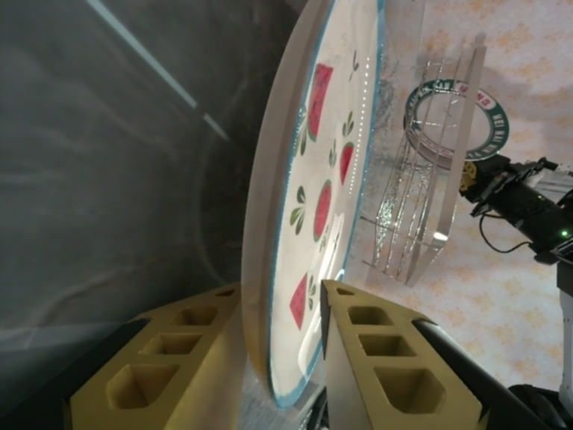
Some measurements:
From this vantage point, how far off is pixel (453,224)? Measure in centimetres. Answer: 85.1 centimetres
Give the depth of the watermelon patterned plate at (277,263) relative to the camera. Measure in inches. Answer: 3.7 inches
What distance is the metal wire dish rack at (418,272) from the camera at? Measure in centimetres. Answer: 43.9 centimetres
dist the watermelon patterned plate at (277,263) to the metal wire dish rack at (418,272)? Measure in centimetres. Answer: 42.7 centimetres
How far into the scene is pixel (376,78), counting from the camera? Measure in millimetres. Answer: 176 millimetres
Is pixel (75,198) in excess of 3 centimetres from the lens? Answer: Yes
